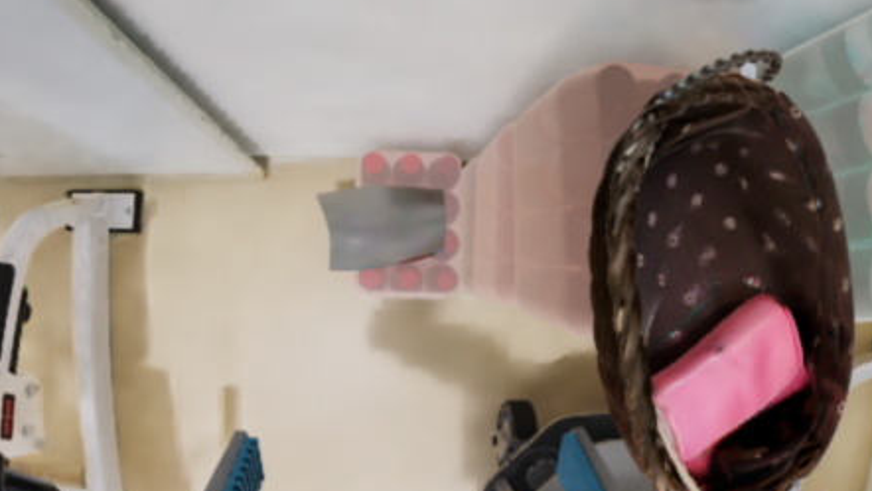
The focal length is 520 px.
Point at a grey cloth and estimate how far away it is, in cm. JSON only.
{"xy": [419, 219], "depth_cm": 81.2}
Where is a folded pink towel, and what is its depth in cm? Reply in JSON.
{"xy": [766, 334], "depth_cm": 31.1}
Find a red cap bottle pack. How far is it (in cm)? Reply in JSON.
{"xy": [411, 172], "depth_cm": 81.8}
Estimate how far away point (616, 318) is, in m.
0.268
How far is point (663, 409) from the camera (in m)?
0.304
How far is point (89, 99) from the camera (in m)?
0.547
